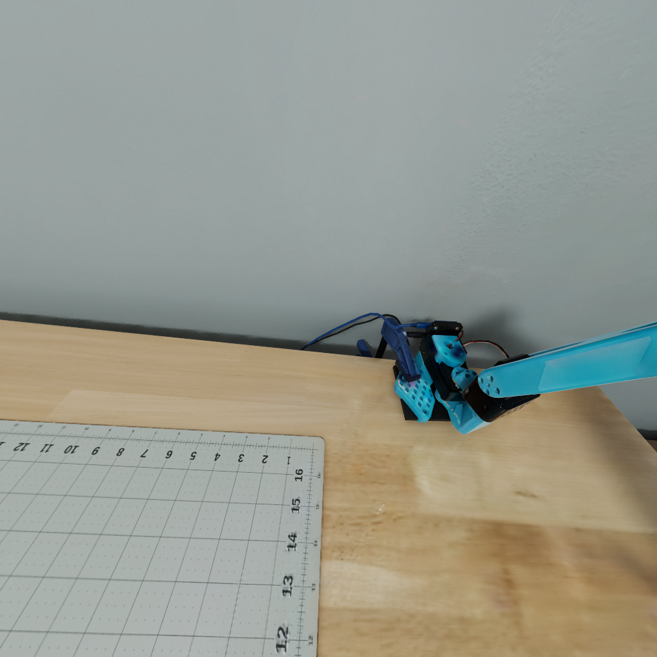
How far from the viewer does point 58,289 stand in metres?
0.416

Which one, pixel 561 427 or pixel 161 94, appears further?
pixel 561 427

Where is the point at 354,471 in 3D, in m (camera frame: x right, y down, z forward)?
(0.028, 0.154, 0.240)

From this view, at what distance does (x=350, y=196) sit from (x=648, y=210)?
1.219 ft

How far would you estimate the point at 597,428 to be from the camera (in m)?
0.292

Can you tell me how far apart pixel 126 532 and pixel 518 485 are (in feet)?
1.262

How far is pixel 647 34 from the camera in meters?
0.187

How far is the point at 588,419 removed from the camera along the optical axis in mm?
299

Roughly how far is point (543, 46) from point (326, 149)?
20.1 cm

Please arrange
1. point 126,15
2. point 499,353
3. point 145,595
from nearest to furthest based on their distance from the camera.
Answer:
1. point 145,595
2. point 126,15
3. point 499,353

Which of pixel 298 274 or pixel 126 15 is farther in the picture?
pixel 298 274

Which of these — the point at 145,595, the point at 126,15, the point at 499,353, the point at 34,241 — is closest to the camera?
the point at 145,595

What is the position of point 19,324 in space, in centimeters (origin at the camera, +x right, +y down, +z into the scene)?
(-48.3, -0.7, 35.0)

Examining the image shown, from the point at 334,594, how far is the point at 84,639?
0.178m

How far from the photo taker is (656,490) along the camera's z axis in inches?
9.69

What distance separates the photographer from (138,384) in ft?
0.962

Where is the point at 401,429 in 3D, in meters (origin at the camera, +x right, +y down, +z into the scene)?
(0.089, 0.124, 0.275)

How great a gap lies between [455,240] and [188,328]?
0.521 m

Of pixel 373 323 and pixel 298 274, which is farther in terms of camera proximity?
pixel 373 323

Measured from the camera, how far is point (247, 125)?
0.239 m

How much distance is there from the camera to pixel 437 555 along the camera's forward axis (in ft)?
0.654

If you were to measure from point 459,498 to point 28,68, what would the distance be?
60.3 cm

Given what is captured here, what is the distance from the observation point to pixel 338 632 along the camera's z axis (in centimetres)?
16.8
